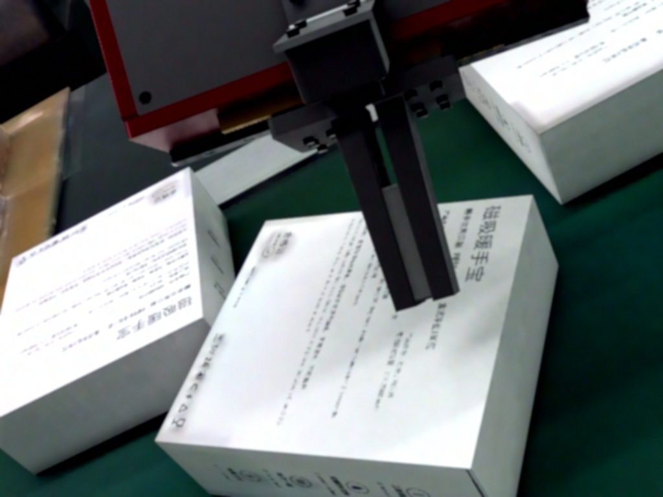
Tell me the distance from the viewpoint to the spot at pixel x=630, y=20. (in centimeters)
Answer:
36.6 centimeters
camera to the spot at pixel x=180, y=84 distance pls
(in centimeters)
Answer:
24.5 centimeters
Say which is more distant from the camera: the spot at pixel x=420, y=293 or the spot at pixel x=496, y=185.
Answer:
The spot at pixel x=496, y=185
